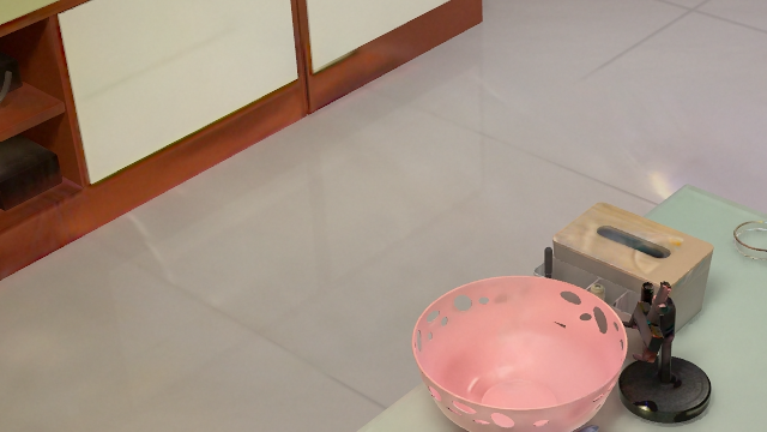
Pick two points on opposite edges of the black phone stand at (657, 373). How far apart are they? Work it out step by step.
Real size ≈ 14.4 cm
Edges: (632, 312), (678, 422)
Size in pixels = √((678 - 632)² + (422 - 312)²) = 119 px
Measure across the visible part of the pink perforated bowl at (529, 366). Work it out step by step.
Real size ≈ 26.0 cm
Edges: (413, 354), (626, 354)
Size in pixels = 626 - 413 = 213 px
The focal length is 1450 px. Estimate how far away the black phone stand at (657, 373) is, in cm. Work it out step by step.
Distance = focal length · real size / size in pixels = 1450 · 14.4 / 119 = 175.5 cm
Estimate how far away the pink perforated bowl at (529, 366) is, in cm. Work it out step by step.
Distance = focal length · real size / size in pixels = 1450 · 26.0 / 213 = 177.0 cm
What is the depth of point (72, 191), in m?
2.867
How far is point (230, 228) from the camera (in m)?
2.918
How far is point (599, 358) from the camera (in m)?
1.815
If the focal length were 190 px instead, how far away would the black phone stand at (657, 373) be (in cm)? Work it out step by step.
Distance = focal length · real size / size in pixels = 190 · 14.4 / 119 = 23.0 cm
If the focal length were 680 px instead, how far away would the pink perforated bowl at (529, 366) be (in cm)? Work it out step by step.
Distance = focal length · real size / size in pixels = 680 · 26.0 / 213 = 83.0 cm
